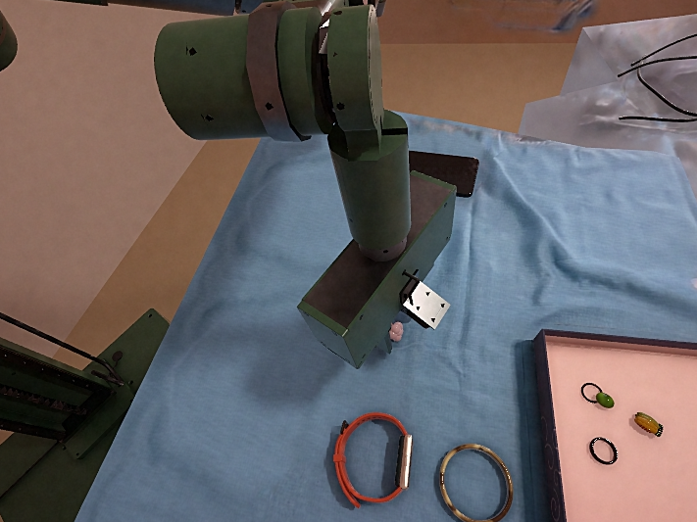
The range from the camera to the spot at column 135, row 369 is 0.989 m.
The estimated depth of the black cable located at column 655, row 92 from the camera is 0.650 m.
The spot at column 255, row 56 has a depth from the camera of 0.149 m.
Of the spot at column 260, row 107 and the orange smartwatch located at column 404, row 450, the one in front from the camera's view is the spot at column 260, row 107.
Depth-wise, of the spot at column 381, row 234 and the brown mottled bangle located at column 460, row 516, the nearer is the spot at column 381, row 234.
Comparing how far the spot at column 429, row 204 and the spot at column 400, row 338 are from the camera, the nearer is the spot at column 429, row 204.
